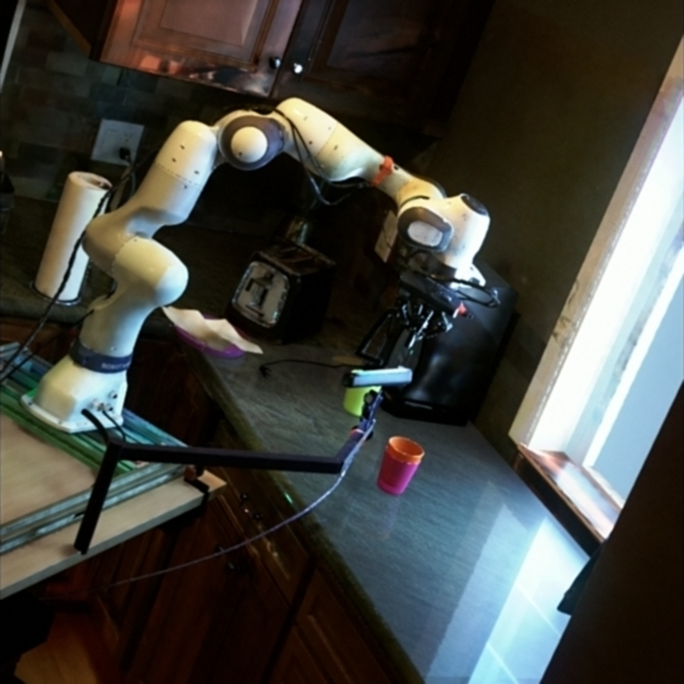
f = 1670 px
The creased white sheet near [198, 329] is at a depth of 12.6 feet.
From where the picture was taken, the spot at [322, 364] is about 12.9 feet away.
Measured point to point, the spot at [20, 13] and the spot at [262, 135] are 3.6 feet apart.
